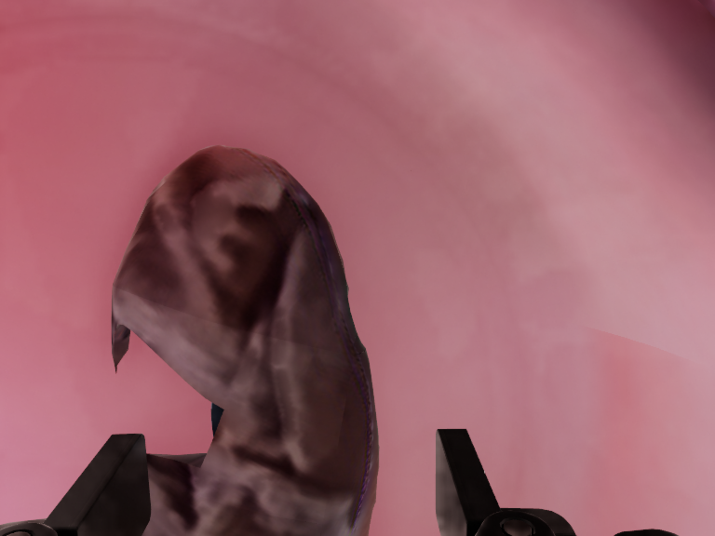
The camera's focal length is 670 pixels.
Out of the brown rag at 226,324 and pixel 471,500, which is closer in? pixel 471,500
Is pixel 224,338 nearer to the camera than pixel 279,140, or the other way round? pixel 224,338
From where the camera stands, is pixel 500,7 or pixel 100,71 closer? pixel 500,7
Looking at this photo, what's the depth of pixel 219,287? 16.3 cm
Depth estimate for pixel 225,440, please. 17.3 cm
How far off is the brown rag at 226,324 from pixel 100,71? 8.3 cm
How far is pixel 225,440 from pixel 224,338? 2.9 cm
